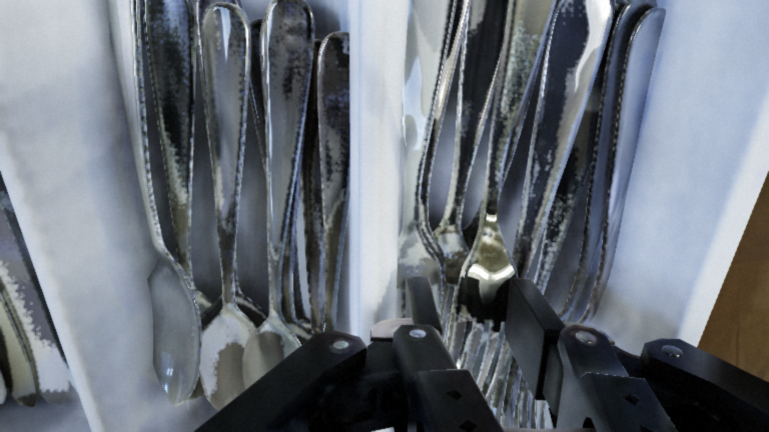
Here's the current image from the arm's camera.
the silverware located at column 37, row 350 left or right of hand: left
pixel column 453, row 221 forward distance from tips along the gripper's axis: 11 millimetres
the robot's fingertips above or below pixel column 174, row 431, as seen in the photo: above
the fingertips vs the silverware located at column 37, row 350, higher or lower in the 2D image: higher
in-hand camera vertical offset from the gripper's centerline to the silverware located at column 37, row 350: down 42 millimetres
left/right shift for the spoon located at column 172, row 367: left 110 millimetres
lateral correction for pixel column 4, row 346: left
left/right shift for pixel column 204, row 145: left 91 millimetres
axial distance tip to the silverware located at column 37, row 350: 39 millimetres
